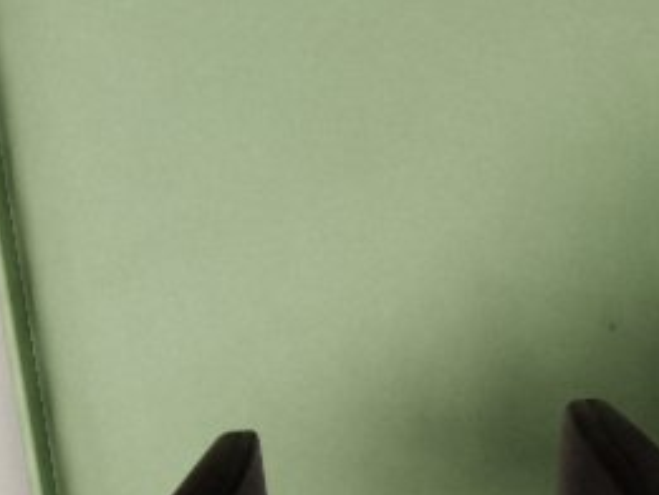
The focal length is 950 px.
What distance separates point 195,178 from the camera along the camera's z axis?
28.0 centimetres

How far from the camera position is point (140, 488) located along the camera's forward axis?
0.28 m

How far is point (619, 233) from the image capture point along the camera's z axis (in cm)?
29.3

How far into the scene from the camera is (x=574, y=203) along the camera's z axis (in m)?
0.29

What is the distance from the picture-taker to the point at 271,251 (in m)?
0.28

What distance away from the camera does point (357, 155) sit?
0.28 metres

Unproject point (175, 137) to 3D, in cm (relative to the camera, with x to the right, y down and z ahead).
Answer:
(-4.4, -3.0, 28.0)

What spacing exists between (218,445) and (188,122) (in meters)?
0.18

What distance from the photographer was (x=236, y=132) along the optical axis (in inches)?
11.08

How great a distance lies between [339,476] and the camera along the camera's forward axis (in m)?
0.28

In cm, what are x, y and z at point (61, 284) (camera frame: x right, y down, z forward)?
(-7.7, 1.1, 27.6)

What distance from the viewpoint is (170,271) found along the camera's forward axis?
11.00 inches

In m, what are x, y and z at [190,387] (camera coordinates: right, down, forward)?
(-0.041, 0.042, 0.280)

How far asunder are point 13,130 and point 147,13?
0.163 feet
